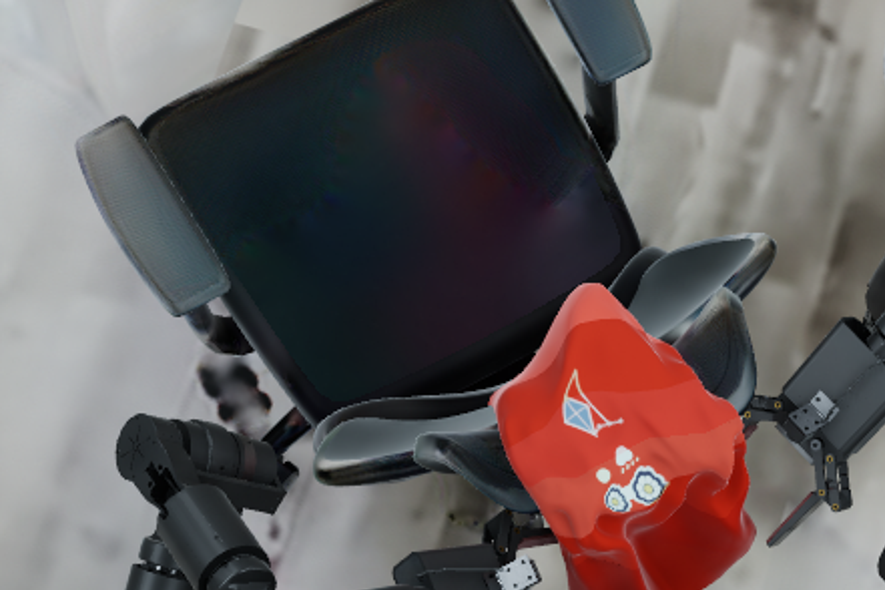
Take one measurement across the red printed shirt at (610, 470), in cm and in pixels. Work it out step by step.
True size ≈ 19.7 cm
Edges: (552, 529), (700, 381)
Size in pixels = √((700 − 552)² + (529 − 381)²) = 209 px
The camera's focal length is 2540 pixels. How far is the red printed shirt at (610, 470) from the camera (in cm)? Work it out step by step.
Distance = focal length × true size / size in pixels = 2540 × 19.7 / 209 = 239.4 cm
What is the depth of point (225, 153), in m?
3.167
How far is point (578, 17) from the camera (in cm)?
296.4
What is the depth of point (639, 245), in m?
3.142
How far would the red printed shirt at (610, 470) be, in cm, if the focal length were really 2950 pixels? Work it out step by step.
Distance = focal length × true size / size in pixels = 2950 × 19.7 / 209 = 278.1 cm
